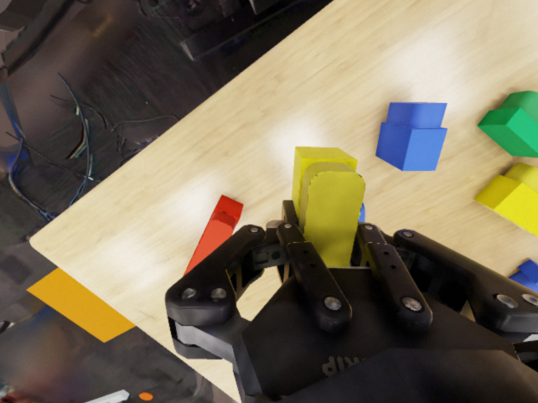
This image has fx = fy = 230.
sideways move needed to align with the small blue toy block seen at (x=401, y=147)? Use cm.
9.2 cm to the right to line up with the small blue toy block seen at (x=401, y=147).
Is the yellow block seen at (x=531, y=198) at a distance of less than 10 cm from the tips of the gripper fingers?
nope
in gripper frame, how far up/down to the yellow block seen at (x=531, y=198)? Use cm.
The up/down move of the end effector in its own frame that lines it up with the yellow block seen at (x=531, y=198) is 2.4 cm down.
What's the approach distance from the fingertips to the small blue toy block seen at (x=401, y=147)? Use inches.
The small blue toy block seen at (x=401, y=147) is 2.6 in ahead.
